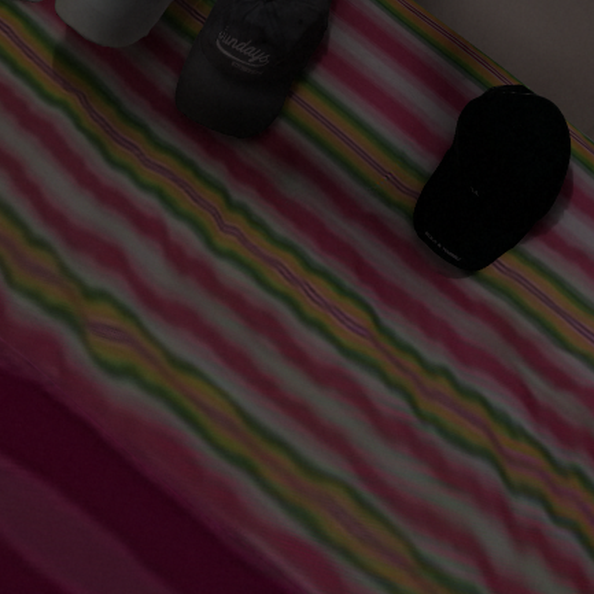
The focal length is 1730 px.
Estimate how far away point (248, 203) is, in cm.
248.2
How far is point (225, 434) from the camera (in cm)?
241.8
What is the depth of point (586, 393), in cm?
240.7
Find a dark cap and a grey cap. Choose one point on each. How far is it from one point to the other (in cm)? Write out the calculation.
Dark cap: at (478, 191), depth ~ 239.2 cm
Grey cap: at (239, 66), depth ~ 244.8 cm
Offset in the image plane ~ 38.1 cm
Depth offset = 244.8 - 239.2 = 5.6 cm
Distance = sqrt(offset in the image plane**2 + depth offset**2) = sqrt(38.1**2 + 5.6**2) = 38.5 cm
